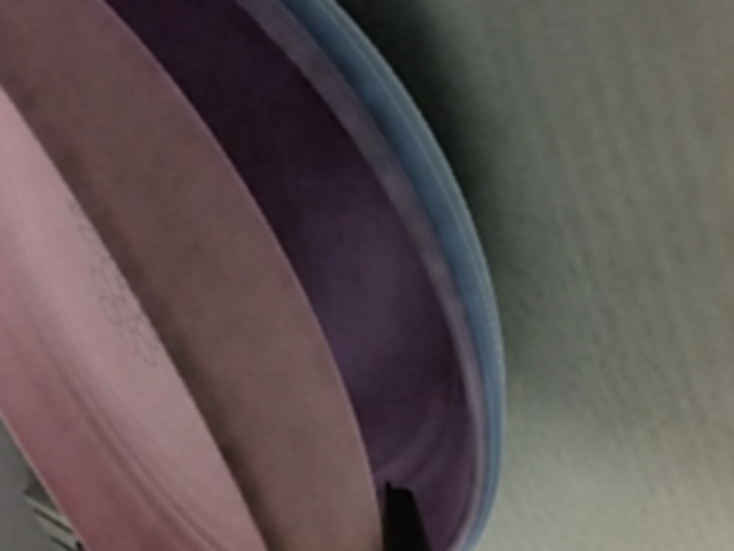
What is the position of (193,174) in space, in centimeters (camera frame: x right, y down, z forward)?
(-2.0, -1.2, 6.8)

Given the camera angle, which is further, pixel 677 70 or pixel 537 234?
pixel 537 234

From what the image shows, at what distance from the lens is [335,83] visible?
0.265 ft

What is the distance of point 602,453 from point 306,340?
3.45 inches

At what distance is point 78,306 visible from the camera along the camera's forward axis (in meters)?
0.183

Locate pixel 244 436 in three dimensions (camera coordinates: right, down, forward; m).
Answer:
(-0.012, 0.016, 0.063)

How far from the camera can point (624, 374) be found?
11.9 centimetres

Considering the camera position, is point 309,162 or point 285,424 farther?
point 309,162

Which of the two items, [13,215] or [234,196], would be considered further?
[13,215]

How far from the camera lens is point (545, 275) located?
0.118 meters

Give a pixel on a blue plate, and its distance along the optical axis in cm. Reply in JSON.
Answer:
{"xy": [342, 54], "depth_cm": 8.2}

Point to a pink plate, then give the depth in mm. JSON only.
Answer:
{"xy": [44, 99], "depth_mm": 57}

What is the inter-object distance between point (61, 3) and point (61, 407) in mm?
186

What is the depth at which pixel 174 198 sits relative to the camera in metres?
0.064

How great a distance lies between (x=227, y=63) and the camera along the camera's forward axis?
121mm

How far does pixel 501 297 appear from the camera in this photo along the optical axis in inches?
5.00

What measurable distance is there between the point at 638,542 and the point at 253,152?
12.3cm

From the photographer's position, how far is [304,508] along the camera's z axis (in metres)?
0.070

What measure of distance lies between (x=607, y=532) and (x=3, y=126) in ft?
0.591
